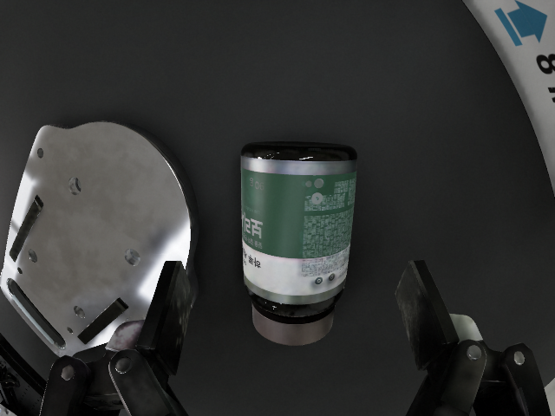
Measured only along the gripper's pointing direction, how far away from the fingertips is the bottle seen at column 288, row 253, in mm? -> 15 mm
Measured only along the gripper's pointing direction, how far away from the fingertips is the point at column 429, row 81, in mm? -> 107 mm
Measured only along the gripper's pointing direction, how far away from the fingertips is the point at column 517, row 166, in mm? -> 86 mm
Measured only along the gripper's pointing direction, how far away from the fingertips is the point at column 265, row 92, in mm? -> 103 mm
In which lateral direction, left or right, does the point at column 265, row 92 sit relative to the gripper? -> left
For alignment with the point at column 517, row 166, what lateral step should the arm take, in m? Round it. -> right by 0.20 m
